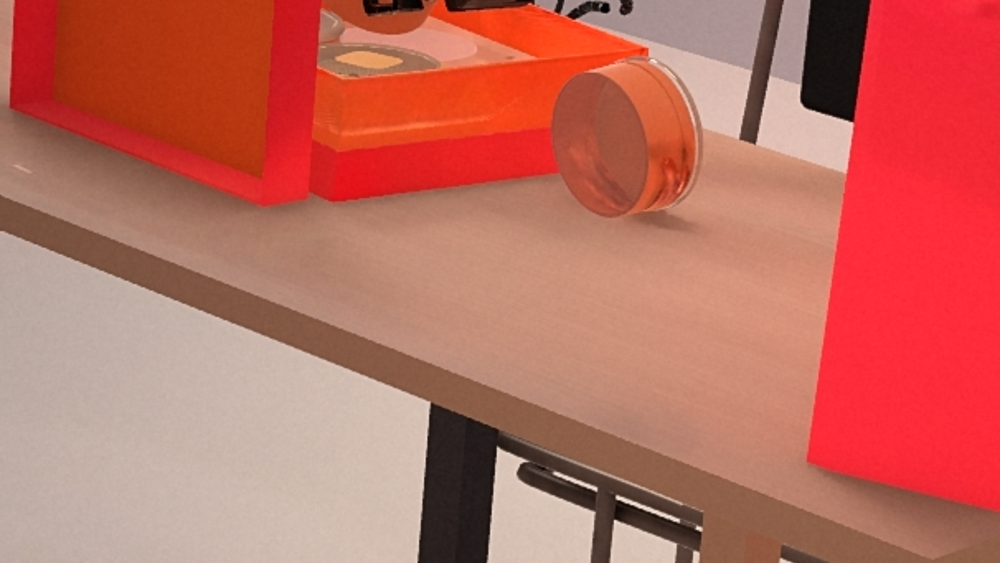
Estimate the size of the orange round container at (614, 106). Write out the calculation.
Actual span ~ 10.8 cm
Edges: (599, 67), (643, 211)
Apparent span = sqrt((643 - 599)**2 + (211 - 67)**2) = 151 px
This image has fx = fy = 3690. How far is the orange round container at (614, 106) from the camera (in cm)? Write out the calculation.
Depth = focal length * actual span / apparent span = 3690 * 10.8 / 151 = 263.9 cm
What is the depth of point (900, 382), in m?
2.173
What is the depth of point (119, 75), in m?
2.748
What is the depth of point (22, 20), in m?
2.764
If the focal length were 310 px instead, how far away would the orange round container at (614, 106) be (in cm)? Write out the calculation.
Depth = focal length * actual span / apparent span = 310 * 10.8 / 151 = 22.2 cm
